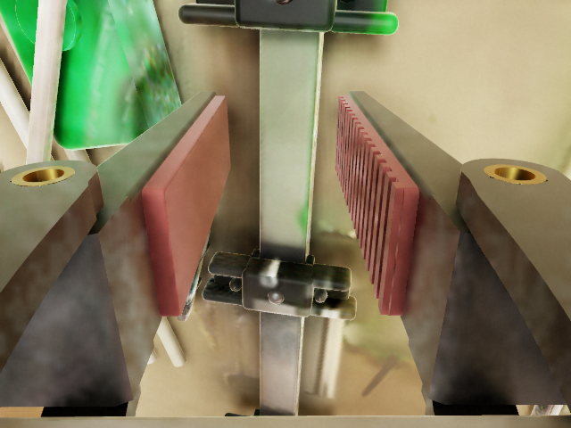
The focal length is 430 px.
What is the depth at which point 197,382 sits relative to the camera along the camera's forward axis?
0.698 feet

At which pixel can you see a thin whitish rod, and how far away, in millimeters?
[45, 118], 116 millimeters

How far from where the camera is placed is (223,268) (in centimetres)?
14.4

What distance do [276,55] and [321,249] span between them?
0.244 ft

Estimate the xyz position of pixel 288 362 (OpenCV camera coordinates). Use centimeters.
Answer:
(0.1, 5.9, 17.3)

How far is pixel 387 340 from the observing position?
179mm

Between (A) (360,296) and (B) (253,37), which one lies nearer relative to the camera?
(B) (253,37)

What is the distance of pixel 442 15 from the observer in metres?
0.119

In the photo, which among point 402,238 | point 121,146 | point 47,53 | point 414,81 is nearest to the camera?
point 402,238

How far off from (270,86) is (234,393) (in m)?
0.156

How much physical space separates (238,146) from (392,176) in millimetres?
93

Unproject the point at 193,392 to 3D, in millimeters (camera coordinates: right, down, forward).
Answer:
(-46, 90, 217)

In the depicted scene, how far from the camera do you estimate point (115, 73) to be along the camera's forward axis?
0.114 meters

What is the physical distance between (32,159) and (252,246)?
7.9 cm

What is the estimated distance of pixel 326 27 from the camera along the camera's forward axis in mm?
101

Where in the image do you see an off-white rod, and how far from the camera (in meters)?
(173,347), 0.195 meters

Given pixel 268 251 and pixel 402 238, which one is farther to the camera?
pixel 268 251

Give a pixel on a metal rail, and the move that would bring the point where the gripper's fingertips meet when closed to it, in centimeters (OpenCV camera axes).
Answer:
(287,98), offset (0.1, -1.0, -0.2)

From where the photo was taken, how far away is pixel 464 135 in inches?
5.25

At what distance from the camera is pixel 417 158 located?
0.217 ft
